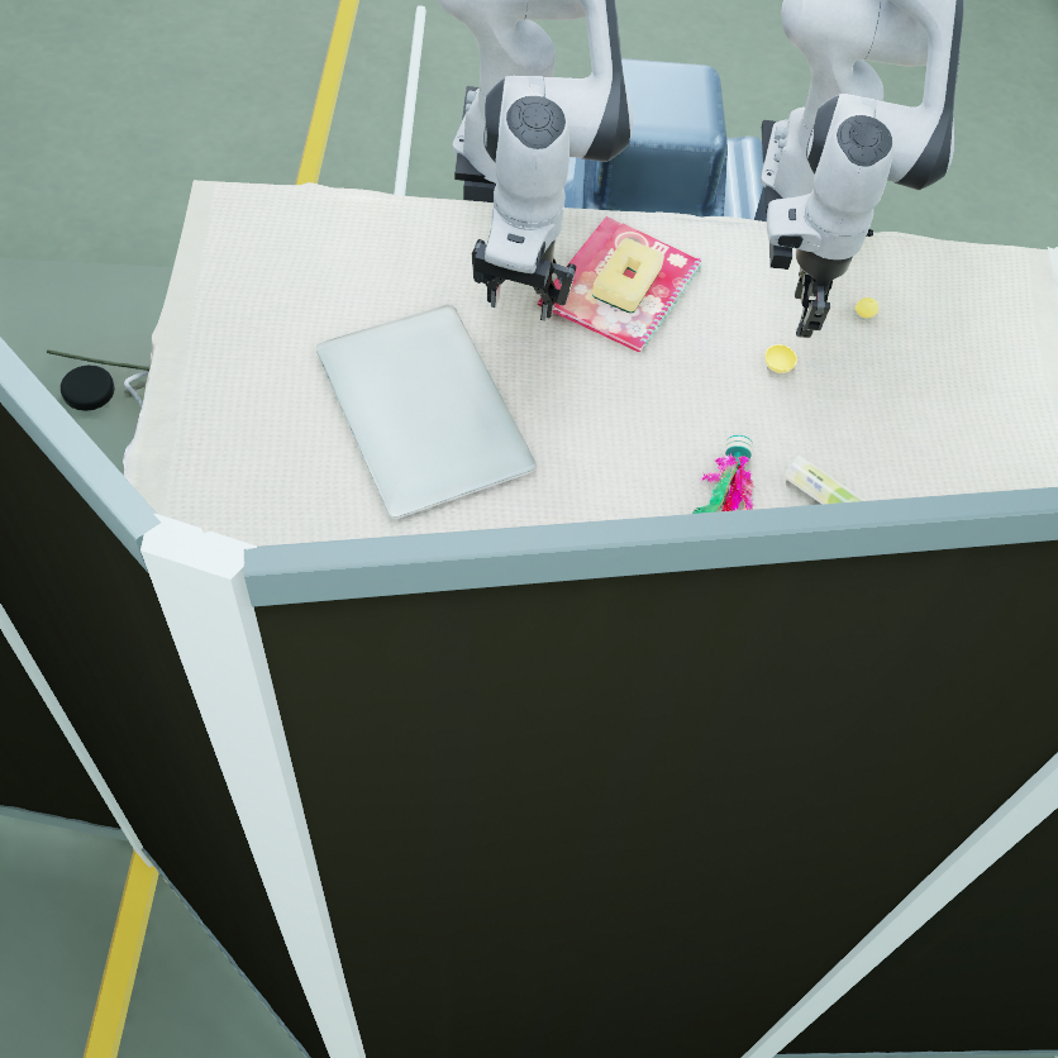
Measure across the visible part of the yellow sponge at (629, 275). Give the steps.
Physical size: about 7.3 cm
Opposite edges: (607, 262), (649, 288)
Apparent size = sqrt((649 - 607)^2 + (288 - 262)^2) = 49 px
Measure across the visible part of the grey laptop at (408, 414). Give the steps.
Physical size: about 21.0 cm
Opposite edges: (354, 438), (491, 378)
Apparent size = sqrt((491 - 354)^2 + (438 - 378)^2) = 150 px
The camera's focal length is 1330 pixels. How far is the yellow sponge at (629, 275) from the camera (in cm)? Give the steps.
Depth = focal length * physical size / apparent size = 1330 * 7.3 / 49 = 198.1 cm
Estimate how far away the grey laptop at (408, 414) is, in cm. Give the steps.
Depth = focal length * physical size / apparent size = 1330 * 21.0 / 150 = 186.2 cm
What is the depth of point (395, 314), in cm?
192.8
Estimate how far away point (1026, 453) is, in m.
1.941
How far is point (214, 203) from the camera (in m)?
2.000
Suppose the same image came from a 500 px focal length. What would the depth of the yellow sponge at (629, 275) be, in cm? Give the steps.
Depth = focal length * physical size / apparent size = 500 * 7.3 / 49 = 74.5 cm
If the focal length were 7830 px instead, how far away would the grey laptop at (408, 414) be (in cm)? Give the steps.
Depth = focal length * physical size / apparent size = 7830 * 21.0 / 150 = 1096.2 cm
